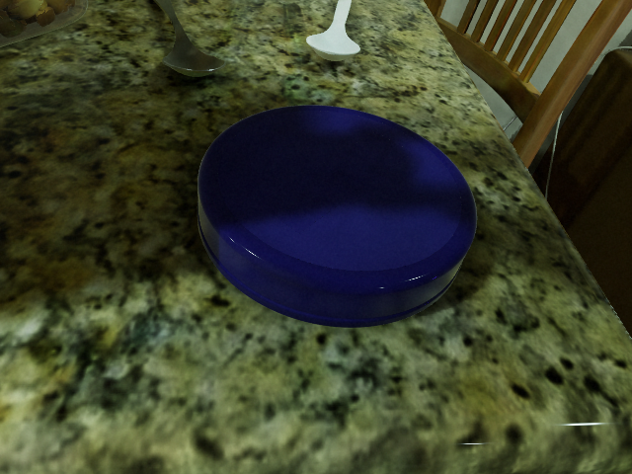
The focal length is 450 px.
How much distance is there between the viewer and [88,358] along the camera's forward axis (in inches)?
5.43

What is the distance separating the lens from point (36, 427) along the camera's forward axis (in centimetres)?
12.3

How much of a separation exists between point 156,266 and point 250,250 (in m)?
0.04

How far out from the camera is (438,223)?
171 millimetres

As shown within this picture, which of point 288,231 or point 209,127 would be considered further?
point 209,127

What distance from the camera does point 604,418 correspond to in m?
0.15

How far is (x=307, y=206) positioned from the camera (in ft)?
0.55

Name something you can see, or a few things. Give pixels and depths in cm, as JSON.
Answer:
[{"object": "wooden chair", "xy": [543, 115], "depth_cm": 82.4}, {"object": "metal spoon", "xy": [188, 60], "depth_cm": 26.9}, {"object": "white spoon", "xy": [336, 44], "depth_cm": 31.5}]

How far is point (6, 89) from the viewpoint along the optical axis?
0.749ft

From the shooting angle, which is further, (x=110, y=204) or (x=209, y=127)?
(x=209, y=127)

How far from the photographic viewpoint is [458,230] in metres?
0.17

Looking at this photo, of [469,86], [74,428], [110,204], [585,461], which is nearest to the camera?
[74,428]

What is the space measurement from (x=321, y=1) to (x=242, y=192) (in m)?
0.28

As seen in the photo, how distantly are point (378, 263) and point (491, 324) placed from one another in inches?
2.10

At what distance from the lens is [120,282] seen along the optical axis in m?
0.16

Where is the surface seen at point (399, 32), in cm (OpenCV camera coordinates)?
(6.7, -16.3, 35.7)

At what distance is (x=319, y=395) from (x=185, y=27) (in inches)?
10.65

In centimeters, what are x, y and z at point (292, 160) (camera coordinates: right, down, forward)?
(-1.0, -3.2, 18.5)
